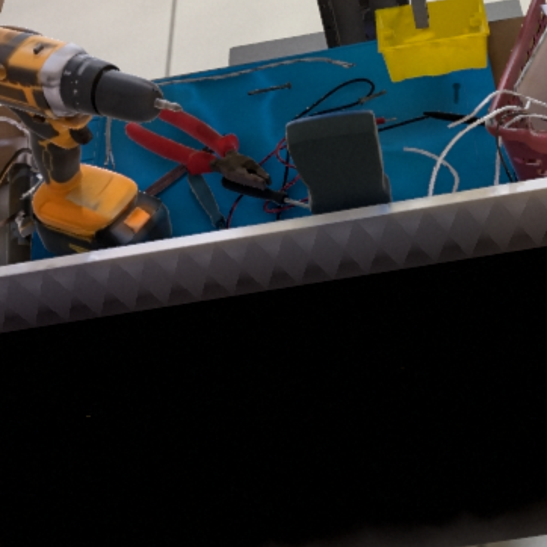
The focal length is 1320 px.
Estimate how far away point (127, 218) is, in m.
1.15
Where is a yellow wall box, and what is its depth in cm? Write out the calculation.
Pixel: (457, 50)
Opposite edges: (377, 47), (489, 29)
Apparent size = sqrt((489 - 377)^2 + (47 - 29)^2) = 113 px
Physical size ≈ 10.9 cm
Distance = focal length * physical size / apparent size = 1320 * 10.9 / 113 = 127.3 cm
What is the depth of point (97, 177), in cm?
117.1
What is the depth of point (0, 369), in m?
1.17
